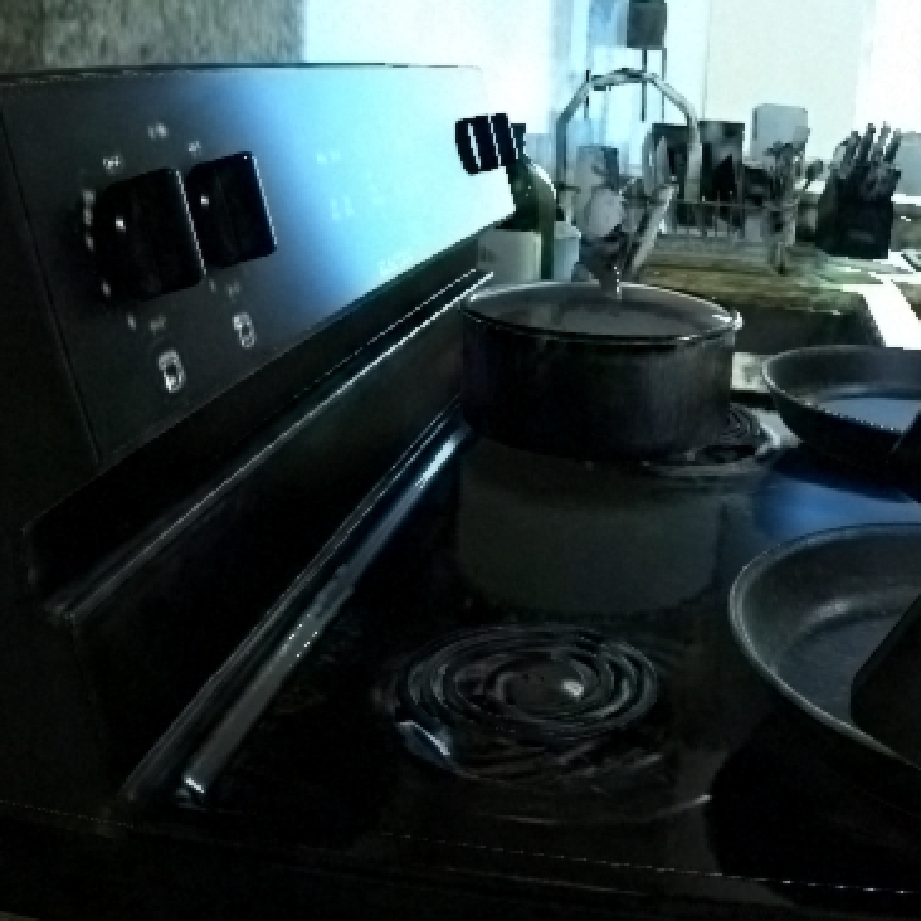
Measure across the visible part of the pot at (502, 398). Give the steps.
Physical span ≈ 19.9 cm
Edges: (461, 378), (729, 392)
Span in pixels = sqrt((729 - 461)^2 + (392 - 378)^2) = 268 px
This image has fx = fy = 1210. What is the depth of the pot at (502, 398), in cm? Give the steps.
Depth = focal length * physical span / span in pixels = 1210 * 19.9 / 268 = 89.8 cm
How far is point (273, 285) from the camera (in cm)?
53.9
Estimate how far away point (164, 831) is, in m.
0.447
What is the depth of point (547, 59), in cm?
164.0
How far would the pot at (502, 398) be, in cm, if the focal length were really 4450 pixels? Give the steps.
Depth = focal length * physical span / span in pixels = 4450 * 19.9 / 268 = 330.4 cm
